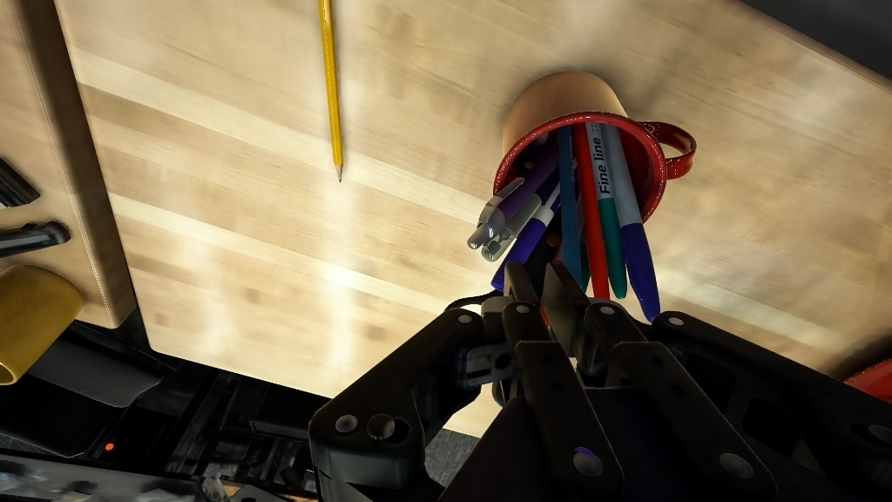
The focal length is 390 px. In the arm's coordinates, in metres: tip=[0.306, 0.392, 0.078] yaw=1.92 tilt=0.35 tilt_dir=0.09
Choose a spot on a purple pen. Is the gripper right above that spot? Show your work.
Purple pen: pixel (524, 190)
Spot straight below the gripper: (523, 190)
Error right in the image ≈ 0.001 m
Error up in the image ≈ 0.000 m
Image right, in the arm's axes = (cos(yaw), sin(yaw)) = (cos(1.92), sin(1.92)) = (-0.342, 0.940)
Image up, in the arm's axes = (-sin(yaw), cos(yaw)) = (-0.940, -0.342)
Move = error right × image right + error up × image up = 0.001 × (-0.342, 0.940) + 0.000 × (-0.940, -0.342) = (0.000, 0.001) m
Target = tip + move = (0.306, 0.392) + (0.000, 0.001) = (0.306, 0.393) m
Length of the move = √(0.000² + 0.001²) = 0.001 m
Lined up (within 0.02 m)? 0.001 < 0.02, so yes
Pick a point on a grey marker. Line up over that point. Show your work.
Grey marker: pixel (625, 191)
Spot straight below the gripper: (523, 190)
Error right in the image ≈ 0.058 m
Error up in the image ≈ -0.001 m
Image right, in the arm's axes = (cos(yaw), sin(yaw)) = (cos(1.92), sin(1.92)) = (-0.342, 0.940)
Image up, in the arm's axes = (-sin(yaw), cos(yaw)) = (-0.940, -0.342)
Move = error right × image right + error up × image up = 0.058 × (-0.342, 0.940) + (-0.001) × (-0.940, -0.342) = (-0.019, 0.055) m
Target = tip + move = (0.306, 0.392) + (-0.019, 0.055) = (0.287, 0.447) m
Length of the move = √((-0.019)² + 0.055²) = 0.058 m
Already lined up (within 0.02 m)? 0.058 ≥ 0.02, so no
